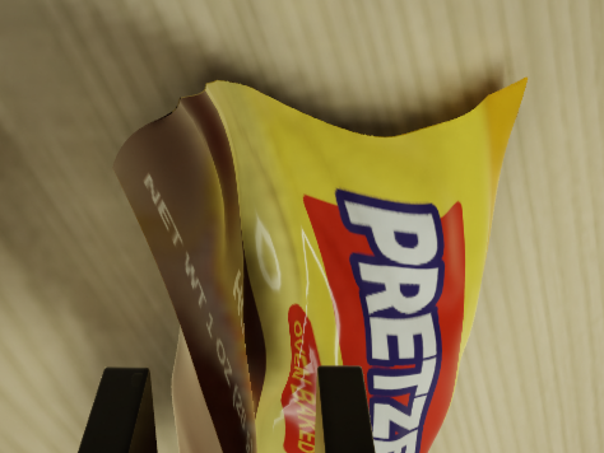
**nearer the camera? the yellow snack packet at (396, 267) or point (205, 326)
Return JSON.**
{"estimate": "point (205, 326)"}

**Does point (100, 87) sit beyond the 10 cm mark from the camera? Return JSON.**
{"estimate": true}

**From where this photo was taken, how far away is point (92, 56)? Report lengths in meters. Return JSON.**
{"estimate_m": 0.146}

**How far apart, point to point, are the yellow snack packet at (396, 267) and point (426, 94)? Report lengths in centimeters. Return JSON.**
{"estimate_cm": 4.3}

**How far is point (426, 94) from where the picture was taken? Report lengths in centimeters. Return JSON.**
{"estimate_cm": 18.6}

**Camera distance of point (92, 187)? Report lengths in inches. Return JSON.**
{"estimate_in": 6.2}

